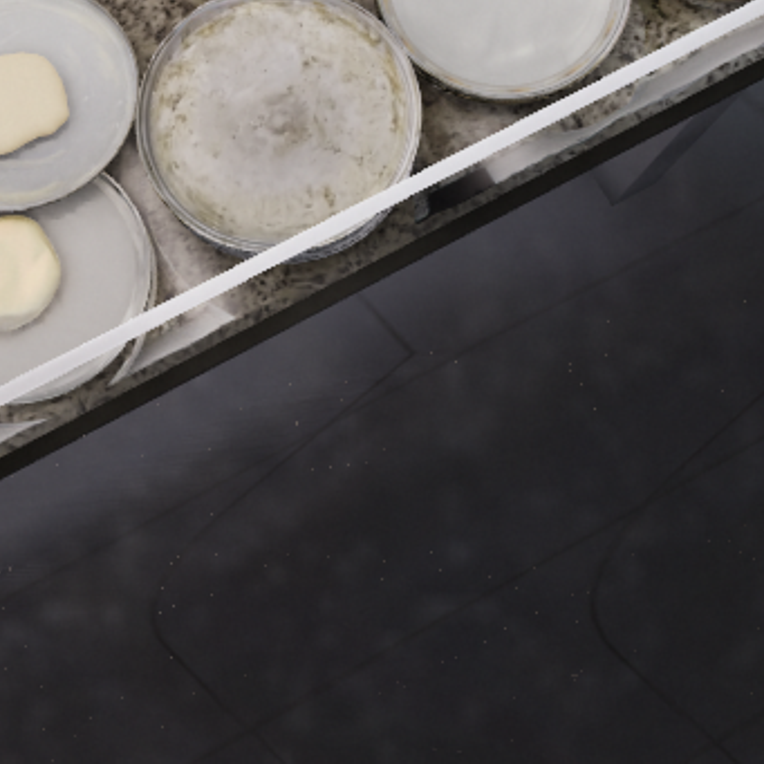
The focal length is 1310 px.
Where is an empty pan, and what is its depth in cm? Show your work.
Position in the image: (278, 160)
Edges: (145, 173), (400, 42)
Size in the image = √((400 - 145)² + (173 - 42)²) = 287 px
Actual size ≈ 37.5 cm
Depth = focal length × actual size / size in the image = 1310 × 37.5 / 287 = 171.2 cm
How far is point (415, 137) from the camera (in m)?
1.68
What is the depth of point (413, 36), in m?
1.78
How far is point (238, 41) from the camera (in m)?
1.74
